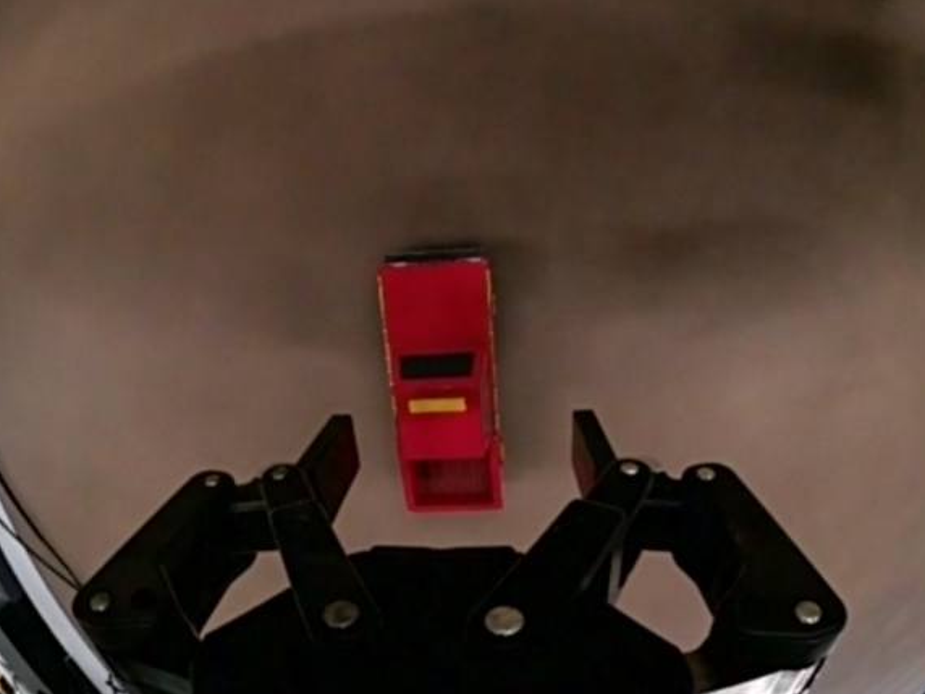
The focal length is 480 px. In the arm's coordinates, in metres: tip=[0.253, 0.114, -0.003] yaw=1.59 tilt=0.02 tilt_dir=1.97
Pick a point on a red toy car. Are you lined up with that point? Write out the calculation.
Red toy car: at (426, 372)
Where the gripper would land: (466, 412)
Offset right in the image ≈ -0.015 m
Offset up in the image ≈ 0.014 m
Image right, in the arm's axes = (cos(yaw), sin(yaw)) = (cos(1.59), sin(1.59)) = (-0.019, 1.000)
Image up, in the arm's axes = (-sin(yaw), cos(yaw)) = (-1.000, -0.019)
Move = offset right · image right + offset up · image up = -0.015 · (-0.019, 1.000) + 0.014 · (-1.000, -0.019) = (-0.014, -0.015) m
New position = tip + move = (0.253, 0.114) + (-0.014, -0.015) = (0.239, 0.099) m
Distance to move = √((-0.014)² + (-0.015)²) = 0.021 m
Lined up (within 0.02 m)? 0.021 ≥ 0.02, so no
